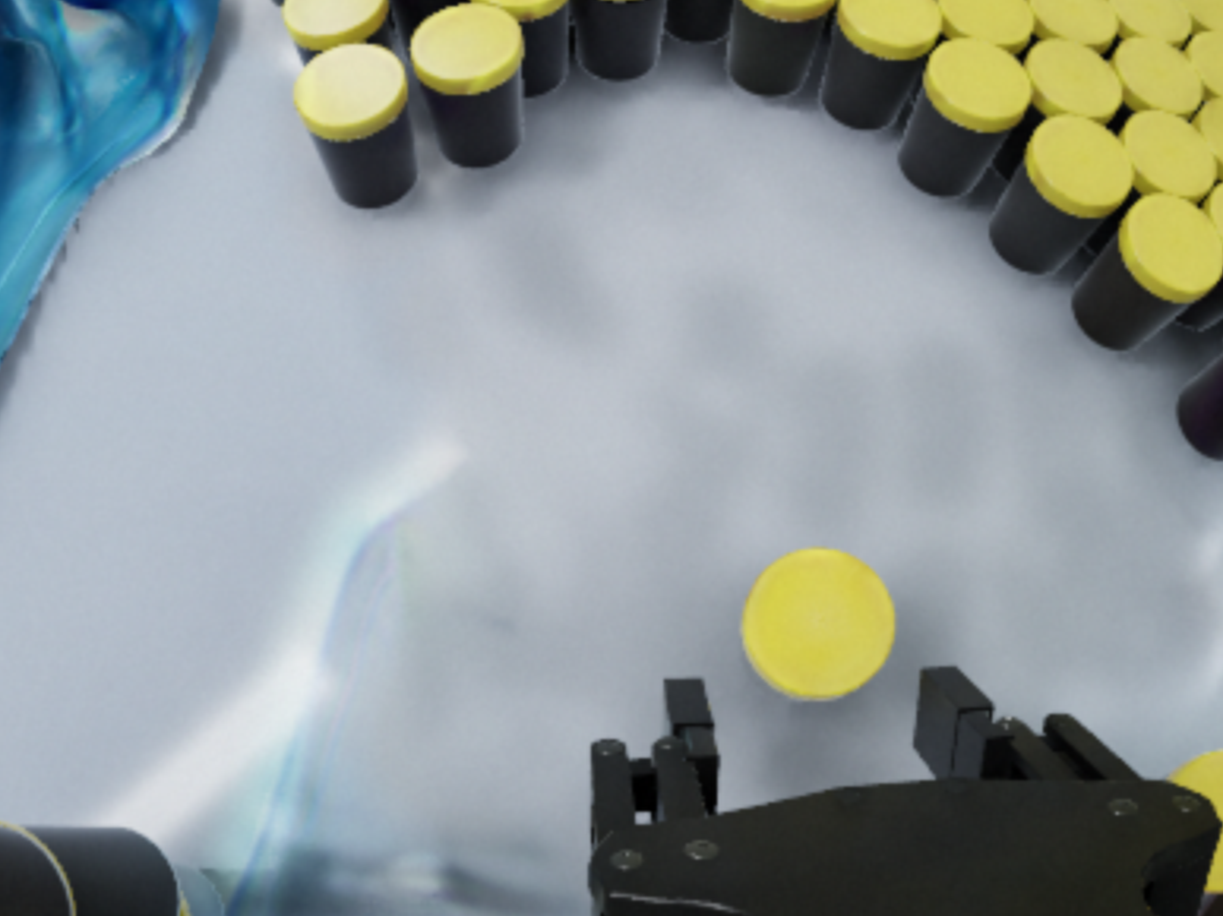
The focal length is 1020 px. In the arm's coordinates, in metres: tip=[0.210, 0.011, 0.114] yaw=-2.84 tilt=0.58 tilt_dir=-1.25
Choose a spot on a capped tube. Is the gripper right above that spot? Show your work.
Capped tube: pixel (801, 630)
Going straight down, the gripper lands at: (765, 755)
Gap right in the image ≈ 0.000 m
Gap up in the image ≈ 0.021 m
Image right, in the arm's axes = (cos(yaw), sin(yaw)) = (cos(-2.84), sin(-2.84)) = (-0.955, -0.297)
Image up, in the arm's axes = (-sin(yaw), cos(yaw)) = (0.297, -0.955)
Move = gap right · image right + gap up · image up = 0.000 · (-0.955, -0.297) + 0.021 · (0.297, -0.955) = (0.006, -0.020) m
Target = tip + move = (0.210, 0.011) + (0.006, -0.020) = (0.216, -0.009) m
Length of the move = √(0.006² + (-0.020)²) = 0.021 m
Lined up (within 0.02 m)? 0.021 ≥ 0.02, so no
